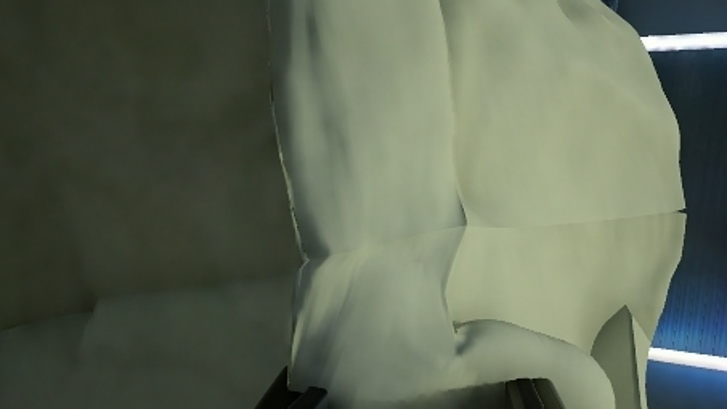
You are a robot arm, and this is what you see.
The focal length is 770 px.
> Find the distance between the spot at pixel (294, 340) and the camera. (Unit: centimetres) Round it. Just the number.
9
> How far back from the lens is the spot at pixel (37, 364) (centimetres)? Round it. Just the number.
22
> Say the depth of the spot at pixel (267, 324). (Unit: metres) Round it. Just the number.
0.18
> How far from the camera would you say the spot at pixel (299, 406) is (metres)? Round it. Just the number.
0.08
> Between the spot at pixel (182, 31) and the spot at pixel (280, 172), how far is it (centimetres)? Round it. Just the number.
4
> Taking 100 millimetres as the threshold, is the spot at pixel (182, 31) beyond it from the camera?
yes
